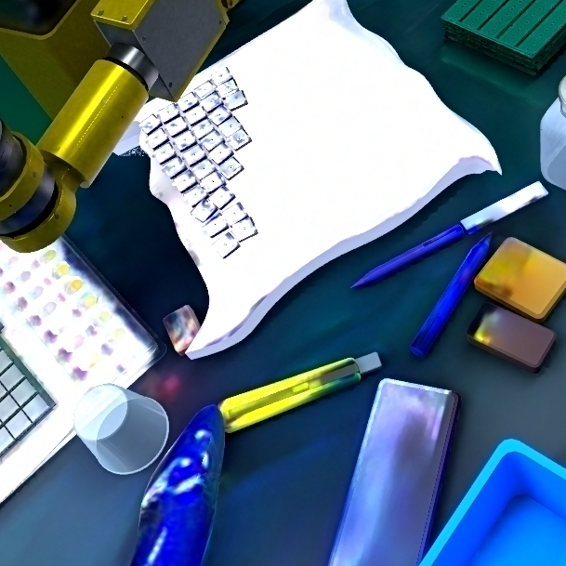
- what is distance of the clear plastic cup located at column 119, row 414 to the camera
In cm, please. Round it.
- About 66 centimetres.
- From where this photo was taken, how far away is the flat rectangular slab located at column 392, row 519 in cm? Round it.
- About 60 centimetres.
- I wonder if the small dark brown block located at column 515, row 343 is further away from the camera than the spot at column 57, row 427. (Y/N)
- N.
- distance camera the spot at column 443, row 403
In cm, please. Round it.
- About 63 centimetres.
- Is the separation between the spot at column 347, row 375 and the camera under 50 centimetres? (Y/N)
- N.
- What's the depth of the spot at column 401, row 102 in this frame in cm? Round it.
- About 78 centimetres.
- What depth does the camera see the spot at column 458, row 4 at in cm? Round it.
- About 83 centimetres.
